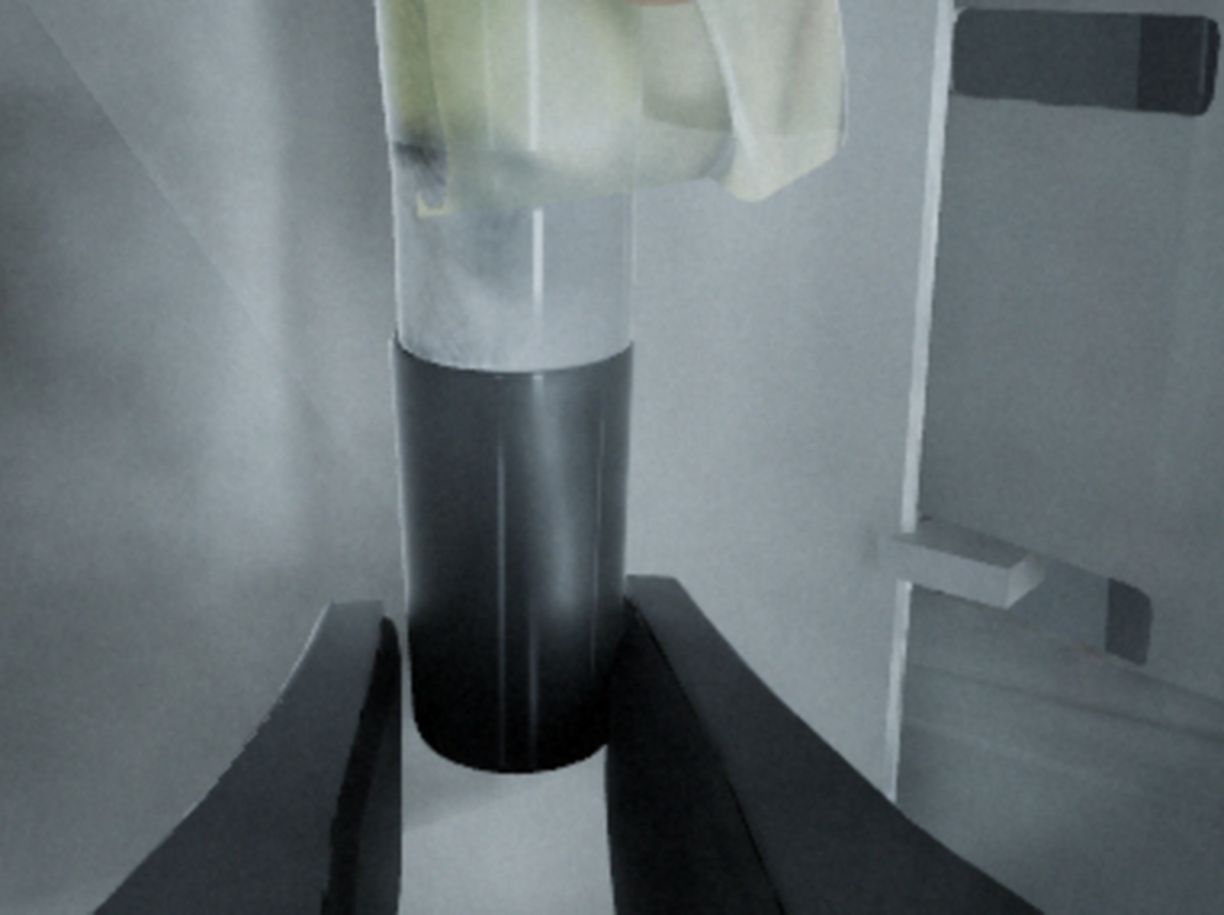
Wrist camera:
The estimated width of the black cylinder is 15 millimeters.
From where the picture was taken, the black cylinder is about 98 millimeters away.
